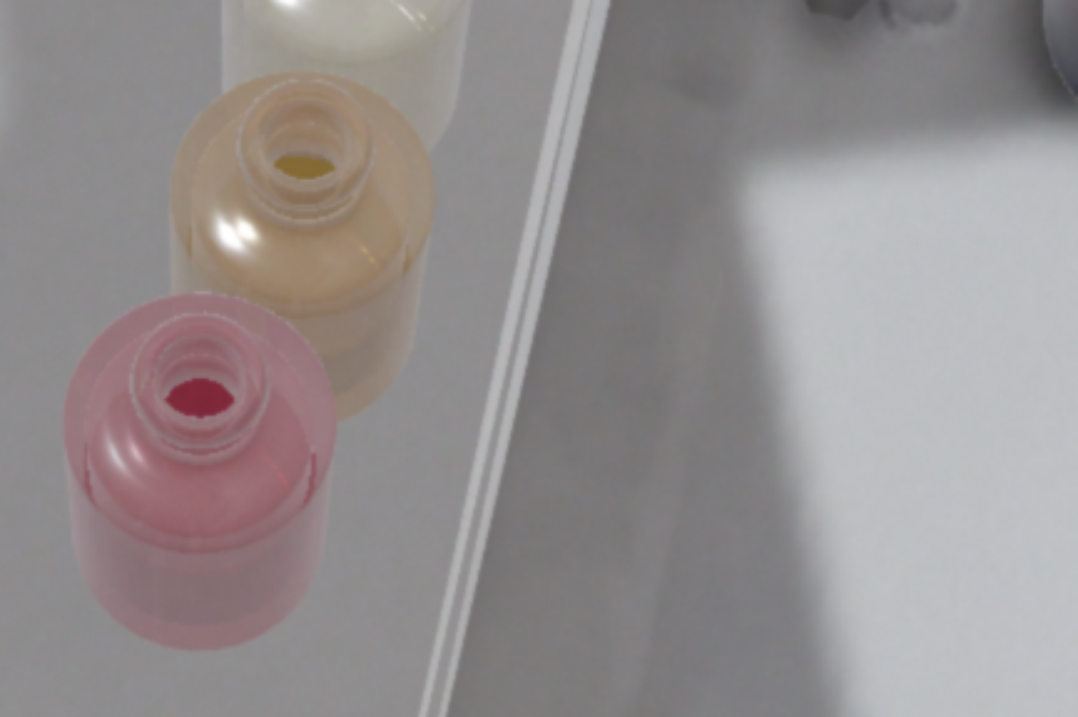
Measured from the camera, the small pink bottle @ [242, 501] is fifty-three centimetres away.
